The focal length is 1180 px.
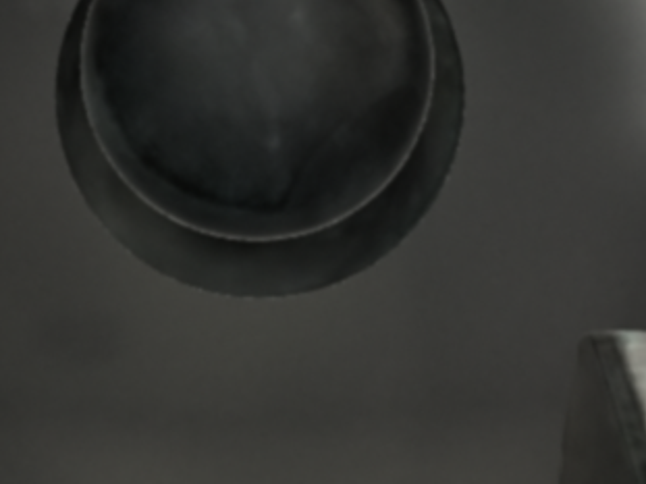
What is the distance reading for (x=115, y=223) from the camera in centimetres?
16.9

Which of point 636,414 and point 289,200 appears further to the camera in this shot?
point 289,200

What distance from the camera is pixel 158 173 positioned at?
0.147 meters

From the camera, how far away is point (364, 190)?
0.490ft

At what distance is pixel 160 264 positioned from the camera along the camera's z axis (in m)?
0.169

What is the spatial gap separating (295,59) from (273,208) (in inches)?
0.73

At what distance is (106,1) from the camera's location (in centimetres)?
14.9

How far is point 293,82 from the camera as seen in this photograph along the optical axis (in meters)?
0.144

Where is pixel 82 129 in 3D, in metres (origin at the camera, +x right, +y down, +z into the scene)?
(-0.034, -0.016, 0.169)

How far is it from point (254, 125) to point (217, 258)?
0.095ft

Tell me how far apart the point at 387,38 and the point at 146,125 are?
0.104ft

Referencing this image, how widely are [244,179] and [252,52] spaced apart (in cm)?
1.6

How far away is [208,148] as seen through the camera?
14.5 centimetres

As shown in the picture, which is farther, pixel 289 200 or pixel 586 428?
pixel 289 200

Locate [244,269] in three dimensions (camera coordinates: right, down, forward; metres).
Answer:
(-0.011, 0.004, 0.168)

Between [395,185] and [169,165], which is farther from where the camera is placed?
[395,185]

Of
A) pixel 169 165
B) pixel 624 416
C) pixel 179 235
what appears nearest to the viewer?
pixel 624 416

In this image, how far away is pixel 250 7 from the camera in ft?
0.475

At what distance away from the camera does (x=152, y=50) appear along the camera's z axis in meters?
0.145

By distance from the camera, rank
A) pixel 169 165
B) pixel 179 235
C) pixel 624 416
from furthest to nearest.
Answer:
pixel 179 235
pixel 169 165
pixel 624 416

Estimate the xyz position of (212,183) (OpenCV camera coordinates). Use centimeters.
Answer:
(-1.4, -0.7, 14.6)

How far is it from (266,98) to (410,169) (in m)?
0.031
